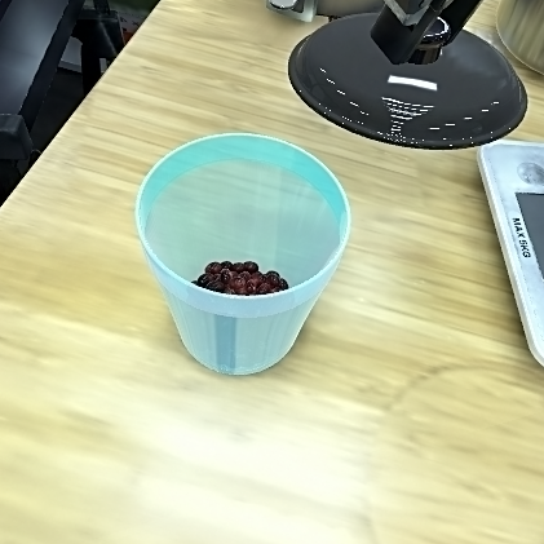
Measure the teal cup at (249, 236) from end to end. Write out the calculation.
Physical size ≈ 8.7 cm
Edges: (205, 136), (295, 339)
Apparent size = √((295 − 205)² + (339 − 136)²) = 222 px
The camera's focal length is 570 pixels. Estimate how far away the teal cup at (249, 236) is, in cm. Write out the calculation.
Distance = focal length × physical size ÷ apparent size = 570 × 8.7 ÷ 222 = 22.3 cm
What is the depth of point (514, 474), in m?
0.241
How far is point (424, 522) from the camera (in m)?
0.225
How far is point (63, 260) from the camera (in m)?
0.270
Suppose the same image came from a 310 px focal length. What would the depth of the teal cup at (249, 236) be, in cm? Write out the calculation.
Distance = focal length × physical size ÷ apparent size = 310 × 8.7 ÷ 222 = 12.1 cm
